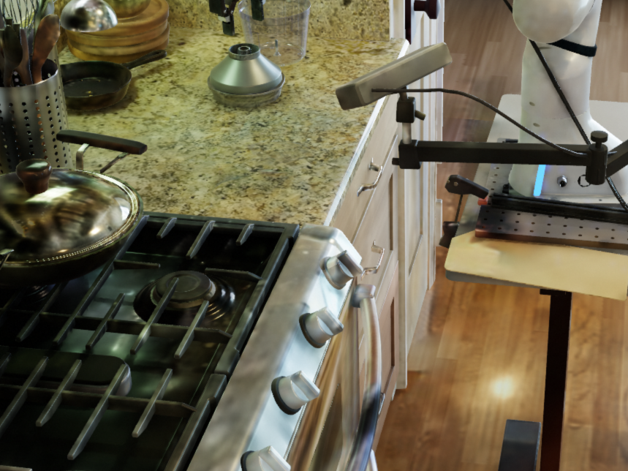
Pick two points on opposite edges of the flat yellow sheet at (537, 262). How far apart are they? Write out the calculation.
True size: about 28.1 cm
Edges: (448, 248), (627, 278)
Apparent size = sqrt((627 - 448)^2 + (278 - 248)^2) = 181 px
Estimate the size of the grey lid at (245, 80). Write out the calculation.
True size: about 11.5 cm
Edges: (222, 104), (267, 58)
Apparent size = sqrt((267 - 222)^2 + (104 - 58)^2) = 64 px
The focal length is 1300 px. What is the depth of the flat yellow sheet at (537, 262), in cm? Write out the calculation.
Depth = focal length * true size / apparent size = 1300 * 28.1 / 181 = 201.8 cm
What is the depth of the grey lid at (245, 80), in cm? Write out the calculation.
Depth = focal length * true size / apparent size = 1300 * 11.5 / 64 = 233.6 cm
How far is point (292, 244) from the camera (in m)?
1.895
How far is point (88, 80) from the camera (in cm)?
236.9
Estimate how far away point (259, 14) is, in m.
2.292
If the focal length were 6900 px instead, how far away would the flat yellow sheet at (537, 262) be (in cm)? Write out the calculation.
Depth = focal length * true size / apparent size = 6900 * 28.1 / 181 = 1071.2 cm
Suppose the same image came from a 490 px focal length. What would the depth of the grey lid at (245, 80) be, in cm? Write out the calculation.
Depth = focal length * true size / apparent size = 490 * 11.5 / 64 = 88.0 cm
